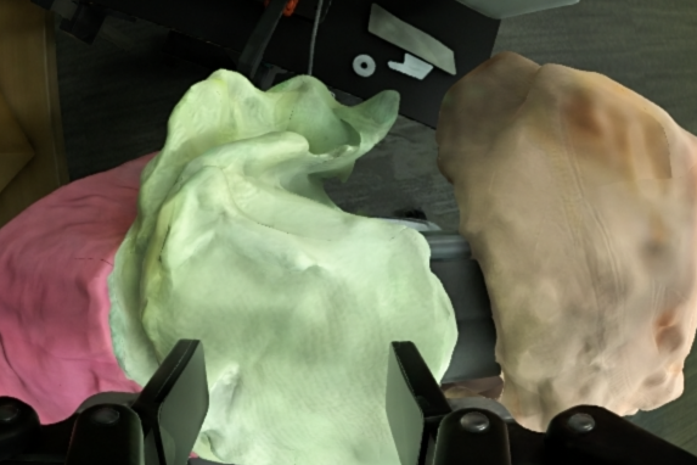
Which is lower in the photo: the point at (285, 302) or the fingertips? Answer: the fingertips
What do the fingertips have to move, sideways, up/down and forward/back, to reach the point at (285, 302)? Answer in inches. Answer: left by 0.1 / up by 0.5 / forward by 0.8
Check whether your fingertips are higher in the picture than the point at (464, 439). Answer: yes
